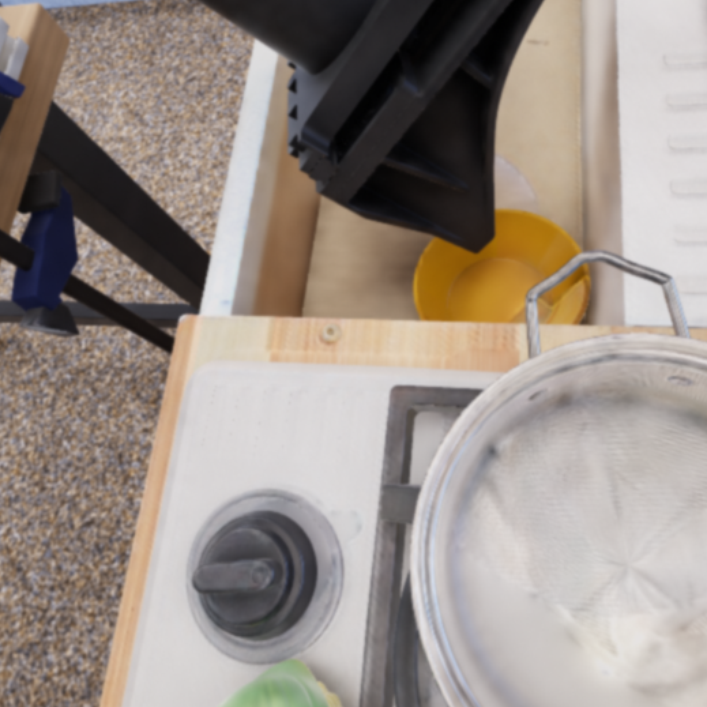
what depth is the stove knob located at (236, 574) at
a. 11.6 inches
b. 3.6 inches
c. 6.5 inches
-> c. 6.5 inches
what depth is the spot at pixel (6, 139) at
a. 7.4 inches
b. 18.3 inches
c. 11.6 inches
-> c. 11.6 inches
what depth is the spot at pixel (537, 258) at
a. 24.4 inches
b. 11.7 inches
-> b. 11.7 inches
